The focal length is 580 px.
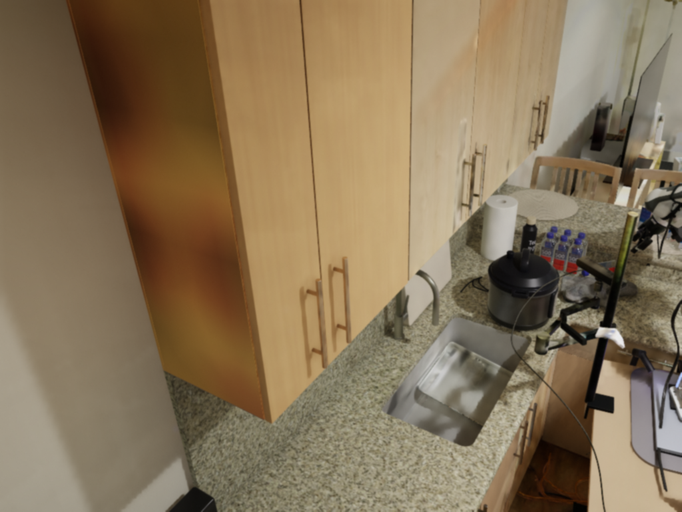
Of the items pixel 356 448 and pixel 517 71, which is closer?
pixel 356 448

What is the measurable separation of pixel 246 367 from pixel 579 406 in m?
1.98

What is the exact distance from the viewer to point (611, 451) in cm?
183.9

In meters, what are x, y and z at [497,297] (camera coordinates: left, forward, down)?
(-0.631, 2.348, 0.165)

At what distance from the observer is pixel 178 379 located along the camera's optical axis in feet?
4.62

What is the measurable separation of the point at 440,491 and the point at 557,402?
118.1cm

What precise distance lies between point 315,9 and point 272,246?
1.382ft

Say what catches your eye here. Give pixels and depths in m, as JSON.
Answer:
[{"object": "cabinet door", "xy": [522, 140], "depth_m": 2.294}, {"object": "bar stool", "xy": [584, 165], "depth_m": 3.331}]

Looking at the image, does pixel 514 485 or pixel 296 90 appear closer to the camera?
pixel 296 90

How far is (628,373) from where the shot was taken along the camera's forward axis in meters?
2.13

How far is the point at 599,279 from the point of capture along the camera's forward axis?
184.7cm

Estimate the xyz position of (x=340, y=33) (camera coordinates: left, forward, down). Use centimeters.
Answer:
(0.1, 108.8, -41.5)

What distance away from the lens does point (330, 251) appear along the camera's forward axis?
1254mm

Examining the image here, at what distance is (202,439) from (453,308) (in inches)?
52.15

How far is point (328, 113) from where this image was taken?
1120mm

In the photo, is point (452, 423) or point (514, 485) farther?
point (514, 485)

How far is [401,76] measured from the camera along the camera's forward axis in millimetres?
1328

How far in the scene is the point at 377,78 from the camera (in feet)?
4.07
